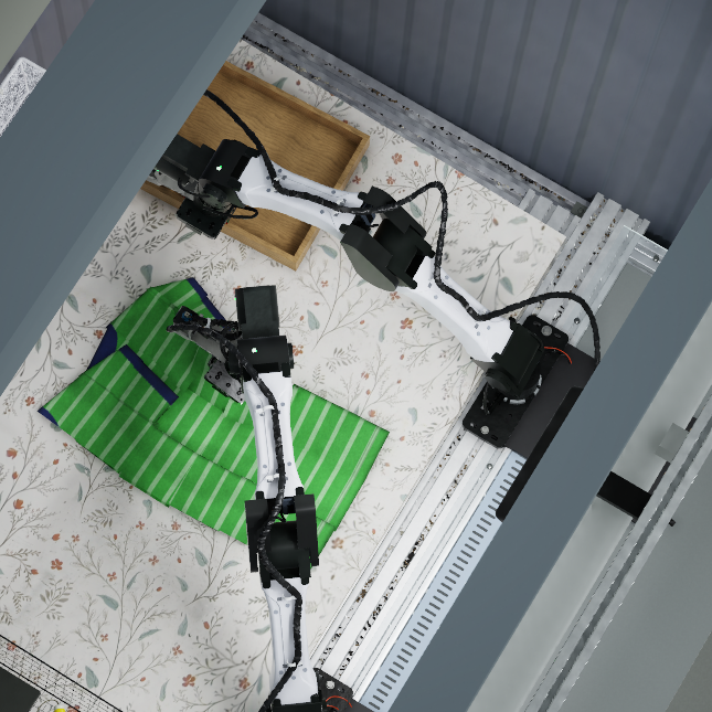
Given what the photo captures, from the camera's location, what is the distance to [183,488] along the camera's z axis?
12.420 ft

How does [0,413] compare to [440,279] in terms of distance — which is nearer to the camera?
[440,279]

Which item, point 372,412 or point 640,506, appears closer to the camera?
point 640,506

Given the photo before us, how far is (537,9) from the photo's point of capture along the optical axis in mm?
3473

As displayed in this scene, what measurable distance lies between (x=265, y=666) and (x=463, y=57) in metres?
0.905

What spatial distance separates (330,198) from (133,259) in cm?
45.7

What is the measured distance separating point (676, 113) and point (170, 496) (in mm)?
905

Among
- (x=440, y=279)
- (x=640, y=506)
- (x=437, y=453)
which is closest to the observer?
(x=640, y=506)

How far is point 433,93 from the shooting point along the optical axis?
3.941 m

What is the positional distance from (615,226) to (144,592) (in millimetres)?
878

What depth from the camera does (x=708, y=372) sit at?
2922 millimetres

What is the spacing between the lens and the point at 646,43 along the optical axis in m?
3.381

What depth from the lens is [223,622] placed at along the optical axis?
3.744 meters

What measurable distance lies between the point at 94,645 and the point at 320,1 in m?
0.987

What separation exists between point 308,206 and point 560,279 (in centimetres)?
50.6

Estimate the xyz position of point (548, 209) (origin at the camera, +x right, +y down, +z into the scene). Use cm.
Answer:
(28.5, -21.8, 393.0)

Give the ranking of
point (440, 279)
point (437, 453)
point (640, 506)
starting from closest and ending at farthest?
point (640, 506) → point (440, 279) → point (437, 453)

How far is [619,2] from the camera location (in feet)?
10.886

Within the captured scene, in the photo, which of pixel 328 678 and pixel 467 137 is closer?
pixel 328 678

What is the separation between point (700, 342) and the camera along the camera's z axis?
2.932 meters

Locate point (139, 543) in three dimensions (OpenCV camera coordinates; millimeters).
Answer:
(-308, 267, 3772)

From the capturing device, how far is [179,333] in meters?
3.681

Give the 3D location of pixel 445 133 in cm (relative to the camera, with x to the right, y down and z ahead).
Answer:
(13.5, -33.7, 400.2)
